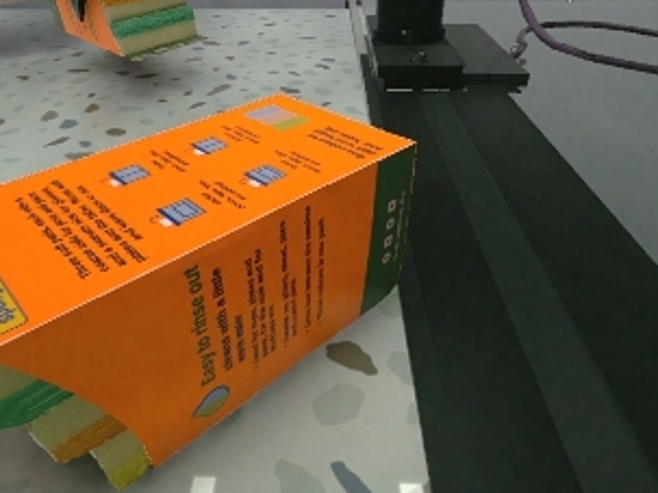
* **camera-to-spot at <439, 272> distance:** 9 inches
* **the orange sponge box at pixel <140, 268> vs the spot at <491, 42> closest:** the orange sponge box at pixel <140, 268>
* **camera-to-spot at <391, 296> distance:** 8 inches
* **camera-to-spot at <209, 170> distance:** 6 inches
